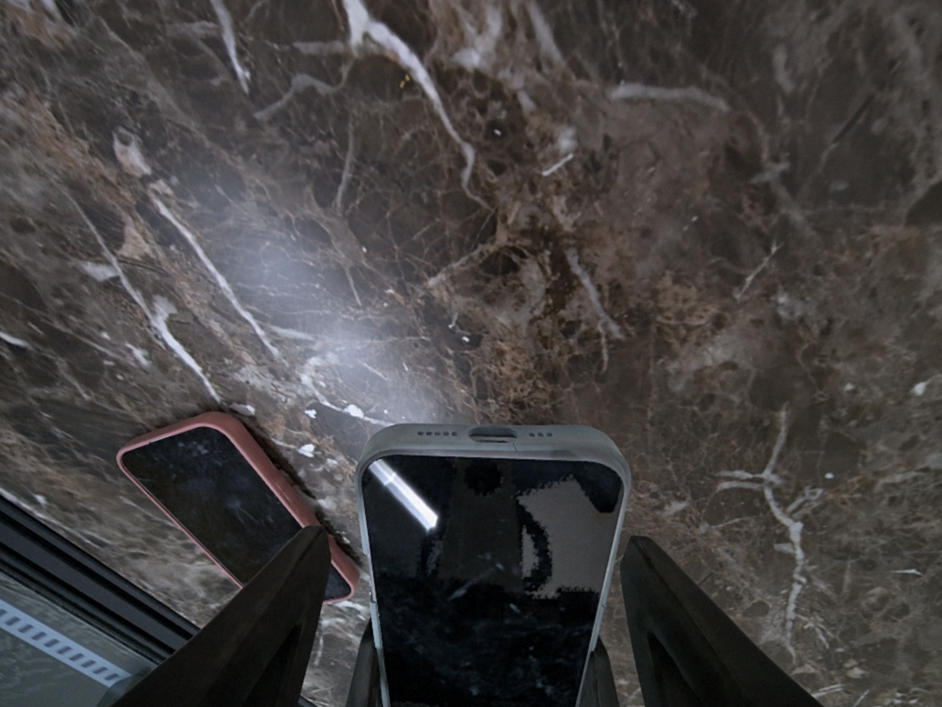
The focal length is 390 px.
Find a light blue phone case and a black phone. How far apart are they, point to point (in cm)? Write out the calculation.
Light blue phone case: pixel (415, 433), depth ≈ 10.2 cm
Black phone: pixel (529, 586), depth ≈ 11.6 cm
Gap in the image plane ≈ 5.9 cm
Depth gap = 11.6 - 10.2 = 1.4 cm
Total distance = √(gap in the image plane² + depth gap²) = √(5.9² + 1.4²) = 6.1 cm
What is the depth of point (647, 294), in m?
0.165
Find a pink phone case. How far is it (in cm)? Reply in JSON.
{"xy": [219, 421], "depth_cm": 19.3}
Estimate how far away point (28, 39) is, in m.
0.136
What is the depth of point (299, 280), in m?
0.170
